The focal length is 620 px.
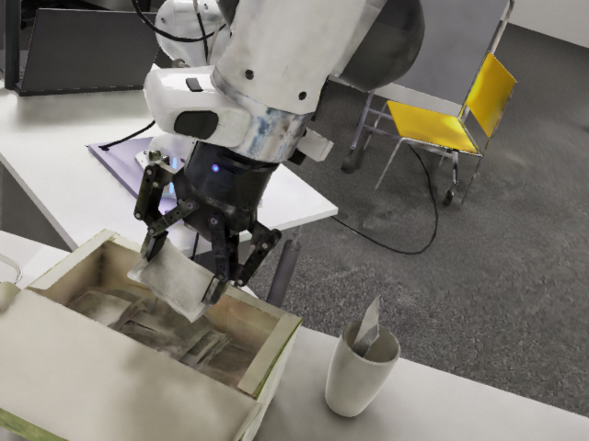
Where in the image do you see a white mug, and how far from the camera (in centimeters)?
(351, 399), 70.6 centimeters

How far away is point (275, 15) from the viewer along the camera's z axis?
1.423 ft

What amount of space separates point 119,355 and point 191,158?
192 mm

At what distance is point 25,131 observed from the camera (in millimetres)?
1341

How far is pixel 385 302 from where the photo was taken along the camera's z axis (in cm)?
244.5

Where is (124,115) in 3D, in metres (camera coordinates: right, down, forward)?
(-0.418, -0.259, 1.534)

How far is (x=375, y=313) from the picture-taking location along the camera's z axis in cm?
68.9

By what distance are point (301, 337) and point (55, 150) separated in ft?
2.528

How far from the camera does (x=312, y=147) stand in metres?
0.577

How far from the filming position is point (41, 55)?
140.1 cm

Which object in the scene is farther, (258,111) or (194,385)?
(194,385)

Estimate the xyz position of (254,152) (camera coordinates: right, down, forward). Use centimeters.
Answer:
(-3.1, -5.3, 48.7)

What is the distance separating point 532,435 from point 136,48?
1246 millimetres

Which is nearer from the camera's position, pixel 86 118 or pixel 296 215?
pixel 296 215

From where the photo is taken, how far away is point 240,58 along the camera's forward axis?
0.461 metres

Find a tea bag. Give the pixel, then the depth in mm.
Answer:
(179,289), 587 mm

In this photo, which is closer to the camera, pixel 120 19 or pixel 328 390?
pixel 328 390

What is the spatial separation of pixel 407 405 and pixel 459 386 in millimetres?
97

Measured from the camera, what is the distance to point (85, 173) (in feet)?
4.176
